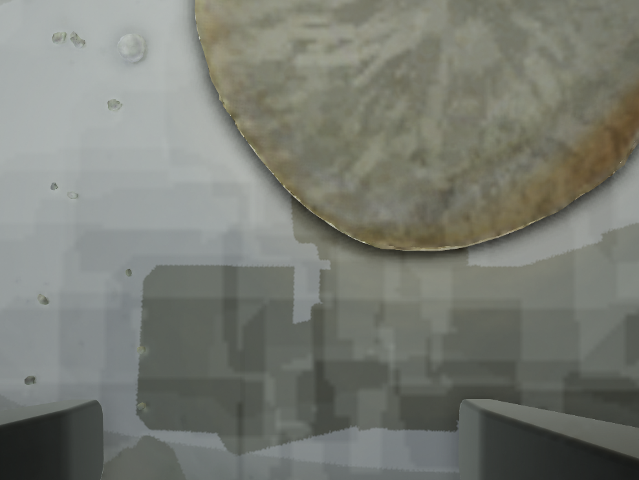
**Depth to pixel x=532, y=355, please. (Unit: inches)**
5.8

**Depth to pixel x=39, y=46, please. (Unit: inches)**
6.3

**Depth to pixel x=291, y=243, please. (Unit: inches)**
6.0

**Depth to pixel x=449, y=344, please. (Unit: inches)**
5.8

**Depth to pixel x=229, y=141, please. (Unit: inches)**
6.1

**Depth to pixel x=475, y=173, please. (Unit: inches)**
5.4

